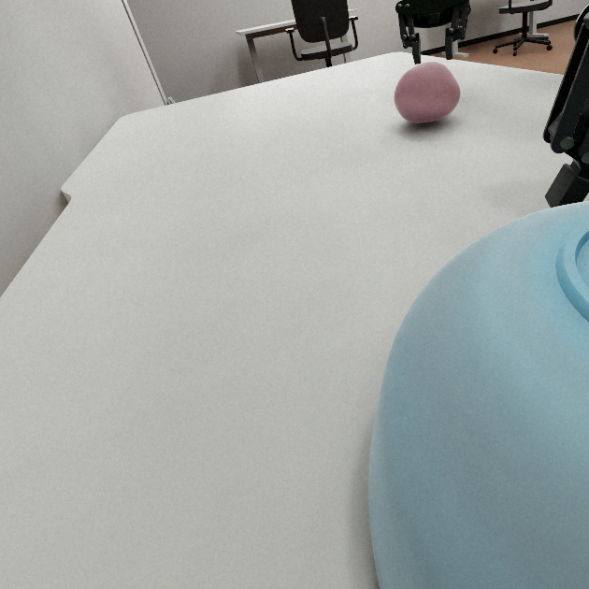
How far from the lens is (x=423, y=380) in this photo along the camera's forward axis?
85mm

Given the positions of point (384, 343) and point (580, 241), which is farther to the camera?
point (384, 343)

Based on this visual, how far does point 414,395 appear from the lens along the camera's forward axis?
0.284 ft

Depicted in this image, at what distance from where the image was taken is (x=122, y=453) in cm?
17.4

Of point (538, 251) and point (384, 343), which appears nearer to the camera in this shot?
point (538, 251)

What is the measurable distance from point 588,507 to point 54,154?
1.815ft

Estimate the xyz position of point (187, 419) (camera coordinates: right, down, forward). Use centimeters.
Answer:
(-3.5, 4.1, 17.5)

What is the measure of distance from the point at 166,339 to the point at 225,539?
100 millimetres

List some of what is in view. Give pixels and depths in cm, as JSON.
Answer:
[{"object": "pink peach", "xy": [413, 102], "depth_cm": 32.4}]

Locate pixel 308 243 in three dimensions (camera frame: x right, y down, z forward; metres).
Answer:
(0.014, -0.039, 0.245)

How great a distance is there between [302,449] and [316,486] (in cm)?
1.3

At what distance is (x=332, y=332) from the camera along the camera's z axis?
184 millimetres

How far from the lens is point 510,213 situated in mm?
208

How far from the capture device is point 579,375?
0.060 meters

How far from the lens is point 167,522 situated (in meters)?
0.149

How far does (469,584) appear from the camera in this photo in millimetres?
69

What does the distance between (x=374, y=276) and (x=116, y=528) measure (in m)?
0.134
